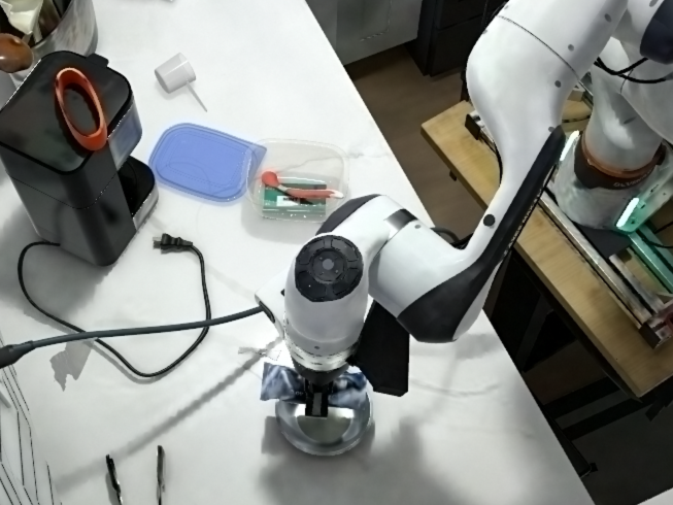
<question>Farther one, the dark blue-grey cable near (1, 360) or the point at (371, 68)?</question>
<answer>The point at (371, 68).</answer>
<question>Farther one, the small black coffee machine near (93, 188) or the point at (667, 36)?</question>
<answer>The small black coffee machine near (93, 188).</answer>
<question>Farther one, the point at (467, 262) or the point at (345, 470)?</question>
<answer>The point at (345, 470).</answer>
<question>Farther one, the point at (651, 434) or the point at (584, 503)?</question>
<answer>The point at (651, 434).</answer>
<question>How long would a straight line from the small black coffee machine near (93, 188) to the dark blue-grey cable near (1, 360) be?</question>
<answer>0.27 m.</answer>
<question>Depth reading at the point at (201, 288)?</question>
<answer>1.46 m.</answer>
